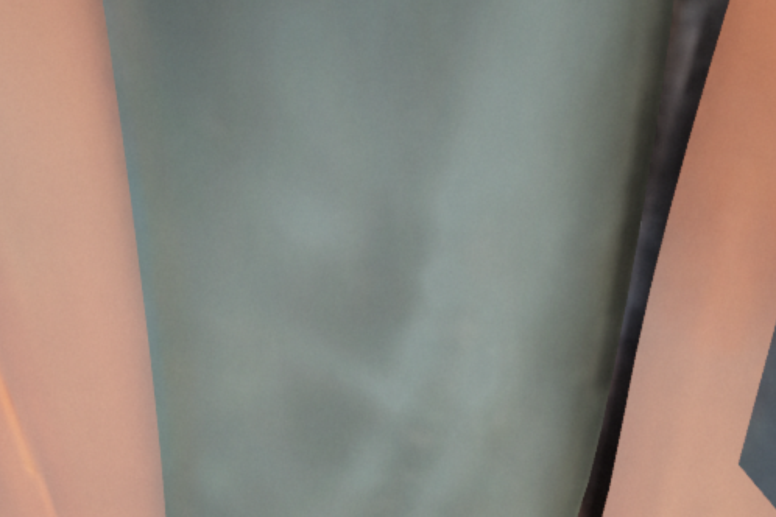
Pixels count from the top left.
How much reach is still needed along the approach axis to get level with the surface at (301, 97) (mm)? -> Looks like 8 millimetres.
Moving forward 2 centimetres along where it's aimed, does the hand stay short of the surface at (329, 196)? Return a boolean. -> False
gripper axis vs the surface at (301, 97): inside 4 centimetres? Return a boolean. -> True
